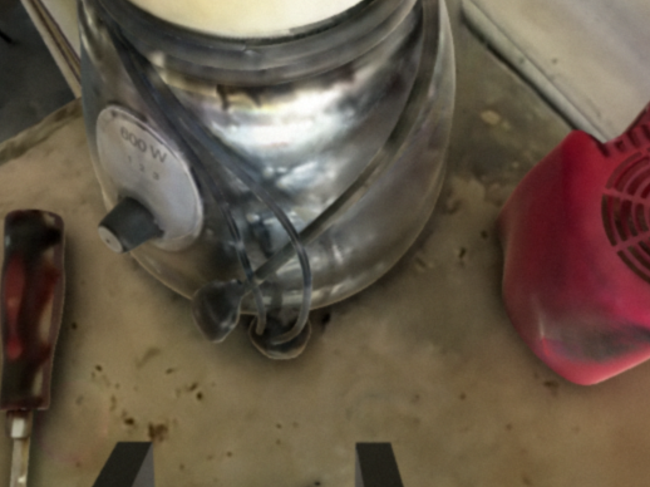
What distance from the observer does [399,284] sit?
344mm

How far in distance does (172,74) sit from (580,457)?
0.857 ft

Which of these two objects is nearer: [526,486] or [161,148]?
[161,148]

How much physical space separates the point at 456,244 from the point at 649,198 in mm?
119

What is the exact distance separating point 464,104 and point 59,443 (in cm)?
29.4

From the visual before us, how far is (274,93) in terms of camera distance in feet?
0.689

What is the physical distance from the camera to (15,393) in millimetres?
295

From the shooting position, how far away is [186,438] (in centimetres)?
31.4

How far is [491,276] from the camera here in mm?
346

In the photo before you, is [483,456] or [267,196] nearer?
[267,196]

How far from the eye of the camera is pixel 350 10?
0.674 feet

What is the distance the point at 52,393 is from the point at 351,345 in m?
0.159

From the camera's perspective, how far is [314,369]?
0.327 meters

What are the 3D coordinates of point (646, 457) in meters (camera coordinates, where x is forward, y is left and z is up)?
(0.314, -0.158, -0.105)

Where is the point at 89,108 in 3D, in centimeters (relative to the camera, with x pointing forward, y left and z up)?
(25.8, 9.7, 5.6)

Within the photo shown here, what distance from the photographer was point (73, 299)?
13.33 inches

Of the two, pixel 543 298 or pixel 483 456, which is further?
pixel 483 456
